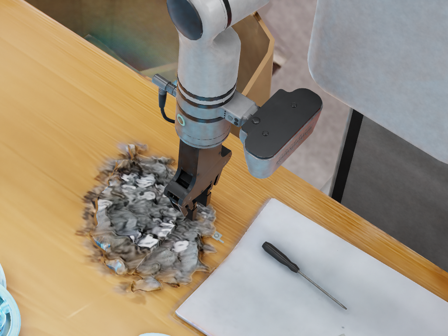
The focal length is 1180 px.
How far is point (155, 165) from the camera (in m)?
1.361
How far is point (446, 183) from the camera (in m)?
1.445
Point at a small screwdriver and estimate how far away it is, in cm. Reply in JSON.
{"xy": [280, 257], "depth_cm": 128.8}
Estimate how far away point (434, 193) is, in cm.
147.3
